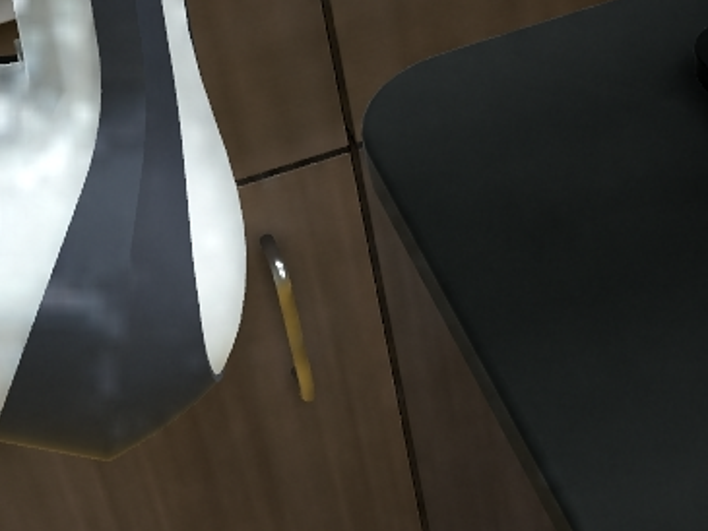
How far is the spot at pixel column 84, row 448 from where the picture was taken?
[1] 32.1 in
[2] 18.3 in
[2] 18.3 in
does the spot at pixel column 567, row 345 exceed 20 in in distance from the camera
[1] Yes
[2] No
[1] Yes
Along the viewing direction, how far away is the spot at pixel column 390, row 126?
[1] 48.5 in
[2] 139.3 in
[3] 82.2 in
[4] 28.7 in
[4] 28.7 in
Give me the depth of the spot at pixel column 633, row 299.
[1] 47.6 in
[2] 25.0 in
[2] 25.0 in
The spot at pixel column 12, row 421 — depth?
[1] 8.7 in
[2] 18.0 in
[2] 18.0 in
